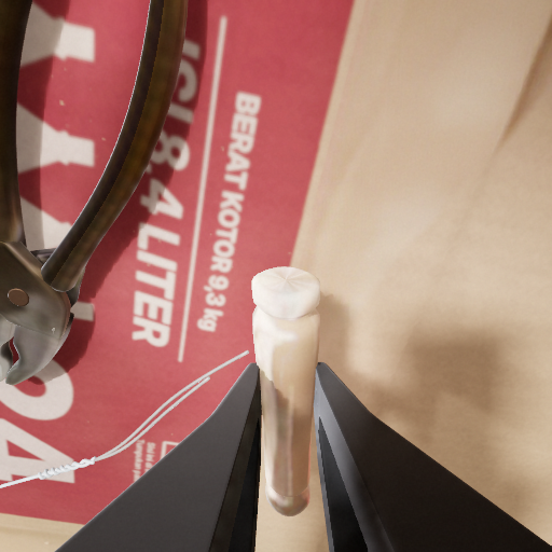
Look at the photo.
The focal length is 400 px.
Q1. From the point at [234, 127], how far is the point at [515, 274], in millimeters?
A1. approx. 103 millimeters

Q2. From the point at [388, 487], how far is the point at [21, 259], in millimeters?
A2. approx. 118 millimeters

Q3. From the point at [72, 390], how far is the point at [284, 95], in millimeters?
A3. approx. 134 millimeters

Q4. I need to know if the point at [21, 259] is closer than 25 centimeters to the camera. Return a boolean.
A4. true

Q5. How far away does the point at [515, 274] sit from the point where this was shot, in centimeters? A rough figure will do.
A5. approx. 13 centimeters

